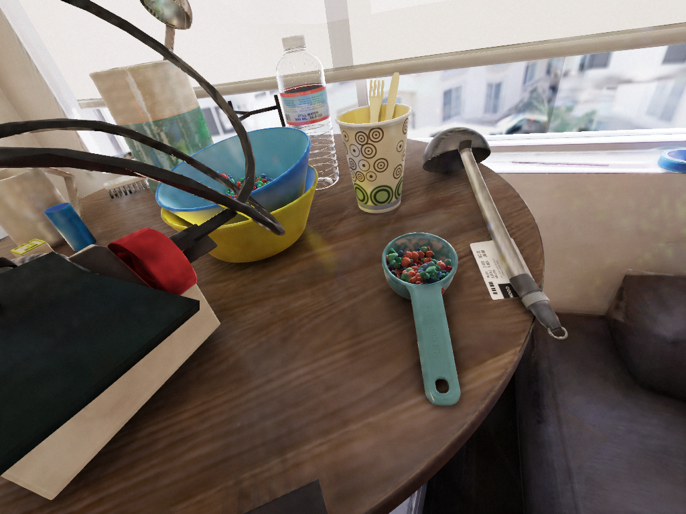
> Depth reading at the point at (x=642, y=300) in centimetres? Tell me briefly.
Maybe 83.1 centimeters.
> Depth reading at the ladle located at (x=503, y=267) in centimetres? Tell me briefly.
Maybe 29.0 centimeters.
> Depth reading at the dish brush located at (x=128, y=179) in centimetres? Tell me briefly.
Maybe 58.4 centimeters.
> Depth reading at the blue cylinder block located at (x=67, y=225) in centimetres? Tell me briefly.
Maybe 41.6 centimeters.
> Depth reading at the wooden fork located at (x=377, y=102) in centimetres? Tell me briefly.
Maybe 39.1 centimeters.
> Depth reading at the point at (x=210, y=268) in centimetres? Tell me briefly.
Maybe 36.0 centimeters.
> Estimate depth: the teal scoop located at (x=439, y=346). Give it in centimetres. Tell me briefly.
About 21.9 centimeters.
